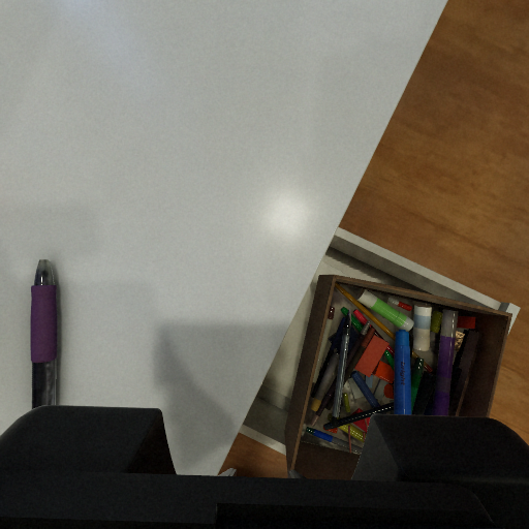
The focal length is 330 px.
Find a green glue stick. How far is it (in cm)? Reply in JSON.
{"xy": [382, 310], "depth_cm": 42.5}
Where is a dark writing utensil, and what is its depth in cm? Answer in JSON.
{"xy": [320, 410], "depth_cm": 43.2}
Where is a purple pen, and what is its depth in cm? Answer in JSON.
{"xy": [49, 318], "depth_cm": 17.3}
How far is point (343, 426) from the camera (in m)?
0.43
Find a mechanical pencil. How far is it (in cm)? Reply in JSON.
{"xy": [336, 421], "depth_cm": 41.3}
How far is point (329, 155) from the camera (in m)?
0.18
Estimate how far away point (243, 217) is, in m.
0.18
